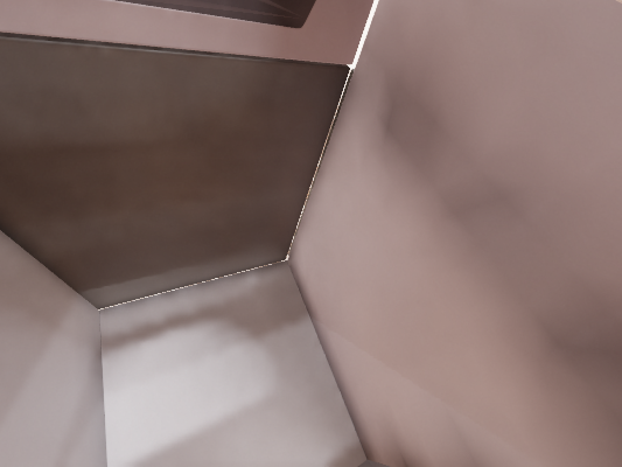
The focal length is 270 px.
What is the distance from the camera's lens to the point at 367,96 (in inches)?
7.27

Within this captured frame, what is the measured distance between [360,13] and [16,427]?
0.324 metres

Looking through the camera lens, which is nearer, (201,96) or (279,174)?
(201,96)

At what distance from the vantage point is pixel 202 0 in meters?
0.133

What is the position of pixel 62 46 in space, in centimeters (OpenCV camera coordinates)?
(-11.4, -8.6, 12.9)

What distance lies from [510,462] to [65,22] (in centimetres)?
30.9

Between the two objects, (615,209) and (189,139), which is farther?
(189,139)

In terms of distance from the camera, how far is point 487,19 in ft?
0.356

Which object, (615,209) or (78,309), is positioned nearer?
(615,209)

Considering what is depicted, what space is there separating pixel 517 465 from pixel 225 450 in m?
0.269

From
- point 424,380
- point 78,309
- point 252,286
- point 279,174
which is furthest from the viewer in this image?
point 252,286

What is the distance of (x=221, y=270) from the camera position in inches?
14.67

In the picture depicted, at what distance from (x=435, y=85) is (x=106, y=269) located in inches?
12.72

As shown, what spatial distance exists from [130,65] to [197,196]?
0.365ft

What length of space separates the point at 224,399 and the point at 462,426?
0.250m

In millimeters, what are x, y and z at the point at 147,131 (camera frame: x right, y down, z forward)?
(-104, -65, 176)

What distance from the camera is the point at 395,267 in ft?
0.638

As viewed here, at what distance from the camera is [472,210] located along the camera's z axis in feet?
0.431

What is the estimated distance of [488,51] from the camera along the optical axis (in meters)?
0.111

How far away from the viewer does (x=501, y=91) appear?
0.109 metres

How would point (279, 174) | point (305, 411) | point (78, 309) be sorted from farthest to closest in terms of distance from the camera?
1. point (305, 411)
2. point (78, 309)
3. point (279, 174)

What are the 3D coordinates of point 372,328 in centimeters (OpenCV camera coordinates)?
(5.8, 8.7, 23.9)

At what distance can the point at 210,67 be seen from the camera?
15.8 cm
